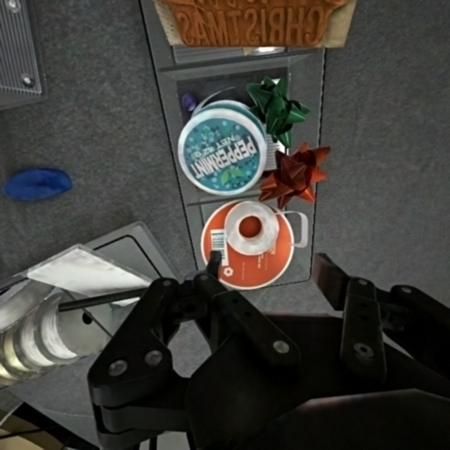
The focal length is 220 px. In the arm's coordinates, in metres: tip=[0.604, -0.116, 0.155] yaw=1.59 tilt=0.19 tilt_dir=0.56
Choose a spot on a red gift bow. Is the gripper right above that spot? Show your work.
Red gift bow: pixel (287, 181)
Where the gripper would land: (248, 219)
Error right in the image ≈ 0.024 m
Error up in the image ≈ 0.049 m
Image right, in the arm's axes = (cos(yaw), sin(yaw)) = (cos(1.59), sin(1.59)) = (-0.019, 1.000)
Image up, in the arm's axes = (-sin(yaw), cos(yaw)) = (-1.000, -0.019)
Move = error right × image right + error up × image up = 0.024 × (-0.019, 1.000) + 0.049 × (-1.000, -0.019) = (-0.049, 0.023) m
Goal = tip + move = (0.604, -0.116) + (-0.049, 0.023) = (0.555, -0.093) m
Distance to move = √((-0.049)² + 0.023²) = 0.054 m
Lined up (within 0.02 m)? 0.054 ≥ 0.02, so no
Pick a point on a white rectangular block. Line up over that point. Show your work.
White rectangular block: pixel (83, 277)
Where the gripper would land: (248, 219)
Error right in the image ≈ -0.175 m
Error up in the image ≈ -0.061 m
Image right, in the arm's axes = (cos(yaw), sin(yaw)) = (cos(1.59), sin(1.59)) = (-0.019, 1.000)
Image up, in the arm's axes = (-sin(yaw), cos(yaw)) = (-1.000, -0.019)
Move = error right × image right + error up × image up = -0.175 × (-0.019, 1.000) + (-0.061) × (-1.000, -0.019) = (0.064, -0.174) m
Goal = tip + move = (0.604, -0.116) + (0.064, -0.174) = (0.668, -0.290) m
Distance to move = √(0.064² + (-0.174)²) = 0.185 m
Lined up before the move (within 0.02 m)? 0.185 ≥ 0.02, so no
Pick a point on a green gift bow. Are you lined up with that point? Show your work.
Green gift bow: pixel (272, 109)
Where the gripper would land: (248, 219)
Error right in the image ≈ 0.010 m
Error up in the image ≈ 0.104 m
Image right, in the arm's axes = (cos(yaw), sin(yaw)) = (cos(1.59), sin(1.59)) = (-0.019, 1.000)
Image up, in the arm's axes = (-sin(yaw), cos(yaw)) = (-1.000, -0.019)
Move = error right × image right + error up × image up = 0.010 × (-0.019, 1.000) + 0.104 × (-1.000, -0.019) = (-0.104, 0.008) m
Goal = tip + move = (0.604, -0.116) + (-0.104, 0.008) = (0.500, -0.108) m
Distance to move = √((-0.104)² + 0.008²) = 0.104 m
Lined up (within 0.02 m)? 0.104 ≥ 0.02, so no
